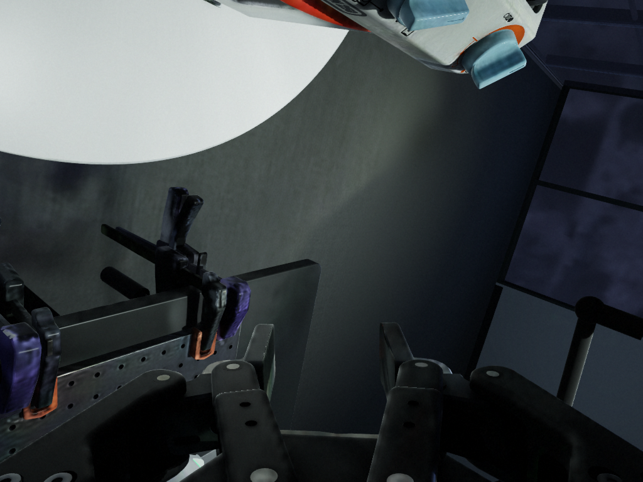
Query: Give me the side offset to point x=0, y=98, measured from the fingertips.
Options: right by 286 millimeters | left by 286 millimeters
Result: left by 286 millimeters
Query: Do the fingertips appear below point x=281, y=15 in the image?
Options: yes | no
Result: yes
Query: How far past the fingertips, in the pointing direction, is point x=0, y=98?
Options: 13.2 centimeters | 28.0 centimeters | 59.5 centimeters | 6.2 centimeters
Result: 28.0 centimeters
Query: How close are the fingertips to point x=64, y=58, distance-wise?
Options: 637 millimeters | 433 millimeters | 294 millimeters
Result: 433 millimeters
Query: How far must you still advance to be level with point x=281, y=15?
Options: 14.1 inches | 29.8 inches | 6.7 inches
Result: 14.1 inches
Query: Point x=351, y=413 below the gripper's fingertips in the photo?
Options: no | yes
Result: yes
